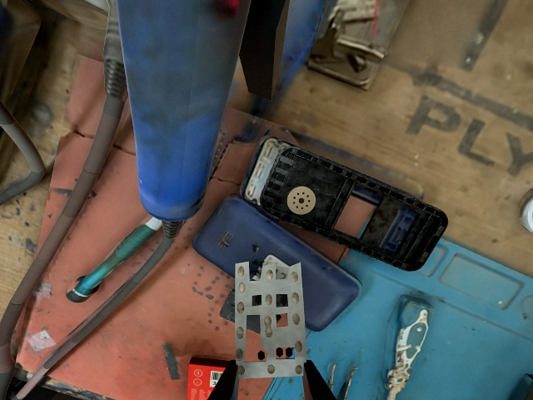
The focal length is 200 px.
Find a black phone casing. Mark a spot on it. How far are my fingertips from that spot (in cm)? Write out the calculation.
Where the fingertips would meet: pixel (269, 368), depth: about 9.6 cm
Black phone casing: pixel (301, 189), depth: about 11.9 cm
Ahead = object depth - fingertip depth = 11.9 - 9.6 = 2.3 cm
Right of the fingertips: about 1.9 cm
Down from the fingertips: about -8.7 cm
Distance = sqrt(ahead^2 + right^2 + down^2) = sqrt(2.3^2 + 1.9^2 + (-8.7)^2) = 9.2 cm
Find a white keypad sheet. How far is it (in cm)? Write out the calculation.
Position in the image: (275, 369)
Edge pixels: (235, 320), (304, 318)
Size in pixels = sqrt((304 - 235)^2 + (320 - 318)^2) = 69 px
Physical size: about 3.3 cm
Depth = focal length * physical size / size in pixels = 200 * 3.3 / 69 = 9.6 cm
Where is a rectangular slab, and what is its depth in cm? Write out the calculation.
Position in the image: (339, 53)
Edge pixels: (319, 21), (387, 46)
Size in pixels = sqrt((387 - 319)^2 + (46 - 21)^2) = 72 px
Physical size: about 4.2 cm
Depth = focal length * physical size / size in pixels = 200 * 4.2 / 72 = 11.7 cm
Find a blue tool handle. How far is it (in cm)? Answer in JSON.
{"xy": [172, 78], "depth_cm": 4.9}
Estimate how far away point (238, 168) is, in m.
0.13
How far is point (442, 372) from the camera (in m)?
0.16
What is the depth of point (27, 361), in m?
0.16
